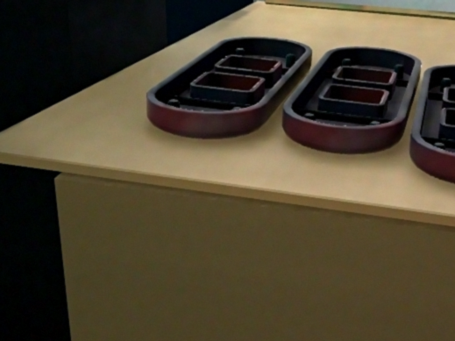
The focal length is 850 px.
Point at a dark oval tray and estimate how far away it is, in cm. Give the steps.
Position in the image: (361, 120)
Endpoints: (296, 88), (410, 111)
Size in pixels = √((410 - 296)² + (111 - 88)²) = 116 px
Actual size ≈ 5.0 cm
Distance from the camera = focal length × actual size / size in pixels = 850 × 5.0 / 116 = 36.6 cm
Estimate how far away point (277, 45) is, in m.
0.438
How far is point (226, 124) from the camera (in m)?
0.315
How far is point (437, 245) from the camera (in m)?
0.277
